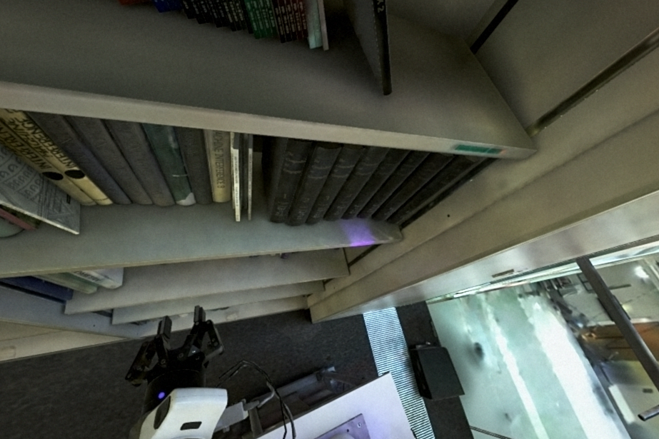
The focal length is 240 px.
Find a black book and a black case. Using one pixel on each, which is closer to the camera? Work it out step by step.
Black book: at (278, 178), depth: about 48.0 cm
Black case: at (438, 380), depth: about 169.9 cm
Depths: 48.0 < 169.9
Closer to the camera: black book
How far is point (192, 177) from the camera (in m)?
0.495
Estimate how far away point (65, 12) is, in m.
0.217
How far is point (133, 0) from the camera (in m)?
0.240
